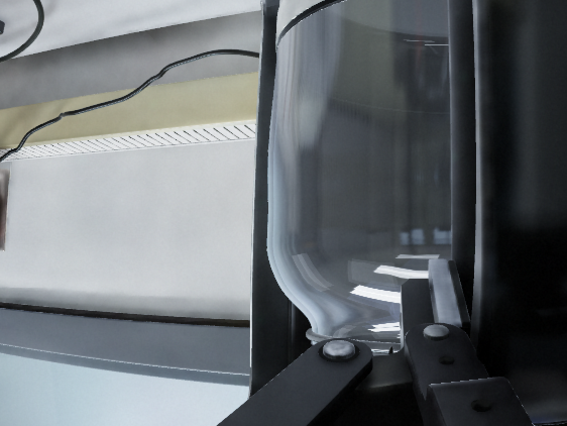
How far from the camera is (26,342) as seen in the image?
828 mm

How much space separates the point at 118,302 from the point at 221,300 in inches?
5.84

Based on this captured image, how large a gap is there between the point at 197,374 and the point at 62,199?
303 mm

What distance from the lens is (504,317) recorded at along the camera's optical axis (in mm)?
104

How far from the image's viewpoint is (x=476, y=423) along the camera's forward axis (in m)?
0.084

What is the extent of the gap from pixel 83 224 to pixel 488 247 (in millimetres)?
776

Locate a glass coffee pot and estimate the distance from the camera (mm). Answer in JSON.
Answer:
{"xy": [473, 114], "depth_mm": 158}

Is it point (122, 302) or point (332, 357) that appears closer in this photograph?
point (332, 357)

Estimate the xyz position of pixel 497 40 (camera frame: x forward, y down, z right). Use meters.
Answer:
(0.106, -0.030, 0.037)

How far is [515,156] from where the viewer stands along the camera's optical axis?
0.104 metres

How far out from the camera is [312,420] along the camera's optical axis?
0.321 ft

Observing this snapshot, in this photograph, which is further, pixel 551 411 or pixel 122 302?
pixel 122 302

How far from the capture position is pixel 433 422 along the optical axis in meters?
0.093

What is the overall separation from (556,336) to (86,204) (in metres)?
0.783

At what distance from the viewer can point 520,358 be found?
0.105 meters

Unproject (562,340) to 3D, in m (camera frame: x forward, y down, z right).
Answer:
(0.102, 0.023, 0.047)

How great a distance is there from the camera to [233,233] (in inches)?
28.58
